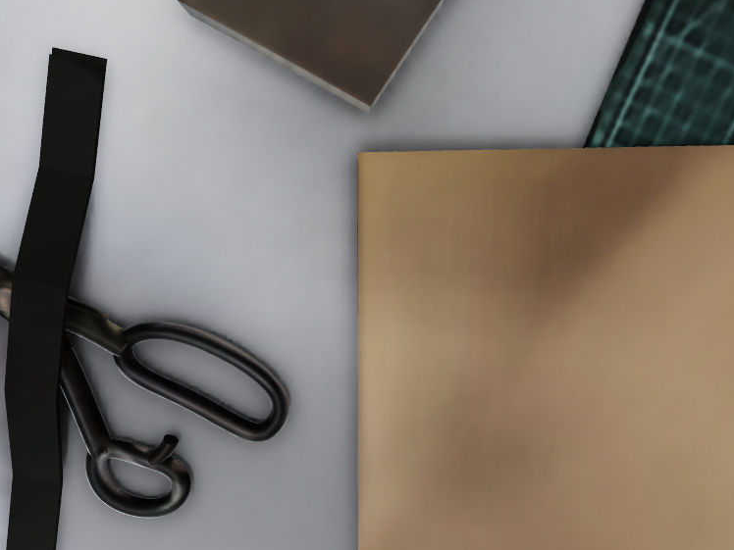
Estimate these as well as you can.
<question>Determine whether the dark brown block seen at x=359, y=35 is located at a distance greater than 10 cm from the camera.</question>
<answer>Yep.</answer>
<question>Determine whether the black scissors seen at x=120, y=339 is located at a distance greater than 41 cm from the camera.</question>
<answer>Nope.</answer>
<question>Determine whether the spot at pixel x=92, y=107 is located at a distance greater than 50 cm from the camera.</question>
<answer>Nope.</answer>
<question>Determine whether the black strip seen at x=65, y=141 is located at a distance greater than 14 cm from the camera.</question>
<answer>Yep.</answer>
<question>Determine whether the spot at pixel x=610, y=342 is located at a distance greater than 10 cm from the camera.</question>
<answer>Yep.</answer>
